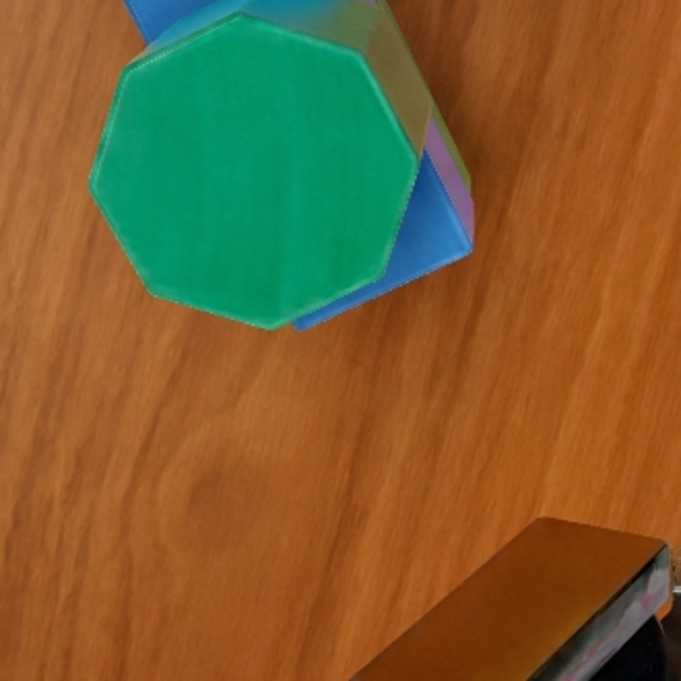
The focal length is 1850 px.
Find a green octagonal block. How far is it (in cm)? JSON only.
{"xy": [310, 128], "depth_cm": 22.5}
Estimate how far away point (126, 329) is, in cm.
31.6
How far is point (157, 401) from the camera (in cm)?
32.0
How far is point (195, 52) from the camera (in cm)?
22.2
